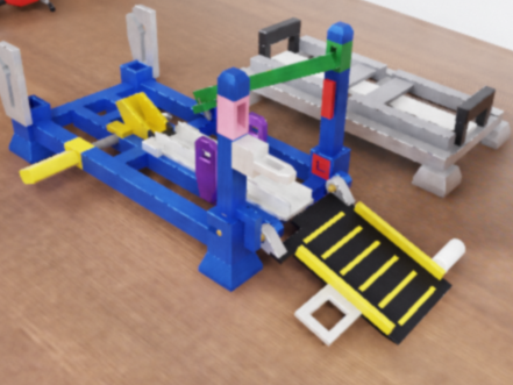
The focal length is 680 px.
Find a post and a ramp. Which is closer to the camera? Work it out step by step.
Post: pixel (250, 155), depth ≈ 35.7 cm
Ramp: pixel (403, 292), depth ≈ 40.9 cm
Comparison: 35.7 < 40.9
Answer: post
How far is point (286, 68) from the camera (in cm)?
44.4
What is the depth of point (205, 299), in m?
0.398
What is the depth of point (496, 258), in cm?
45.7
